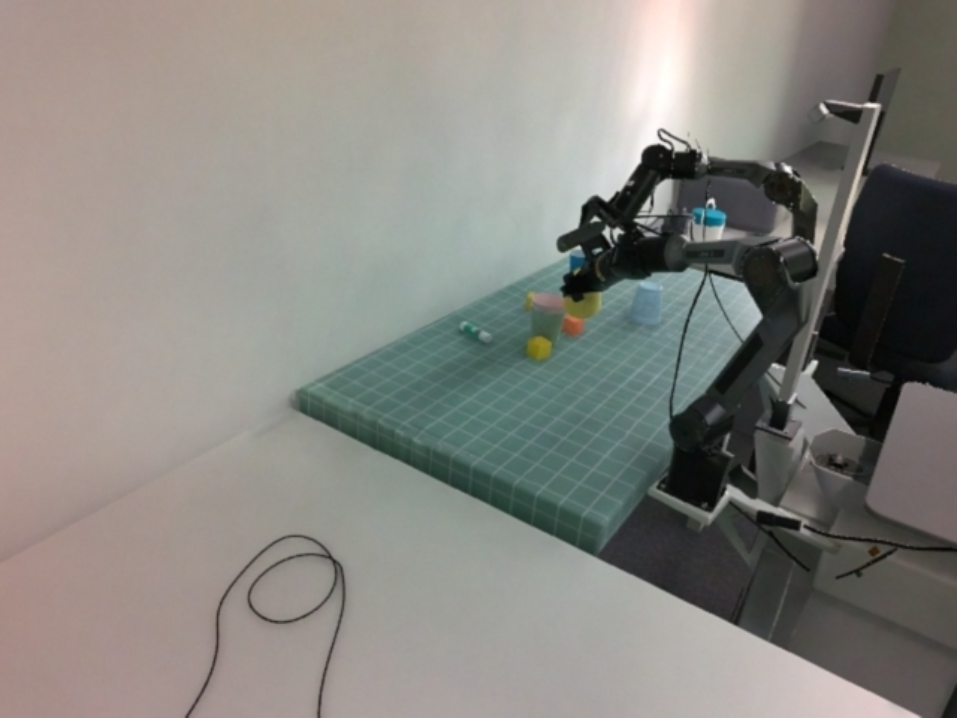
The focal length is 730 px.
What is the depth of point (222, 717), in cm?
78.8
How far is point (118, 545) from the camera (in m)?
0.999
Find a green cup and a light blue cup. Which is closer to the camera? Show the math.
Green cup: pixel (540, 323), depth ~ 151.9 cm
Light blue cup: pixel (649, 290), depth ~ 167.4 cm
Depths: 151.9 < 167.4
Closer: green cup
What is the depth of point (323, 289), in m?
1.311
